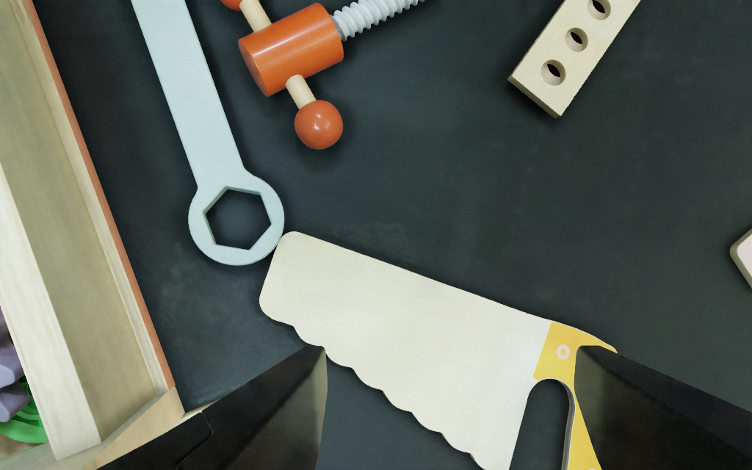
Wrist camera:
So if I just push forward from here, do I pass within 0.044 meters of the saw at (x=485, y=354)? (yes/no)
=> No
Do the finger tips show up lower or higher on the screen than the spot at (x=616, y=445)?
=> The finger tips are higher in the camera image.
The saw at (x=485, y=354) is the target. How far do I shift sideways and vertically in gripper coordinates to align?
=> The sideways and vertical offset from the gripper's axis to the saw at (x=485, y=354) is 0.028 meters to the right and 0.056 meters down.
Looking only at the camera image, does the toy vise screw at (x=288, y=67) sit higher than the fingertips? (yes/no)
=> Yes.
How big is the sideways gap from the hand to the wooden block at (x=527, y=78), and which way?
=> For the wooden block at (x=527, y=78): 0.047 meters to the right.
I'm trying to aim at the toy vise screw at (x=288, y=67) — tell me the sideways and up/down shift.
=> Just 0.055 meters to the left and 0.064 meters up.
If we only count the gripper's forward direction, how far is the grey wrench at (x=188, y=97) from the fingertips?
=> 0.117 meters.
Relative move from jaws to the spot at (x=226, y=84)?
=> It's 0.085 meters to the left, 0.058 meters up and 0.132 meters forward.
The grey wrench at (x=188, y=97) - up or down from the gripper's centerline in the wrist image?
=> Up, toward the grey wrench at (x=188, y=97).
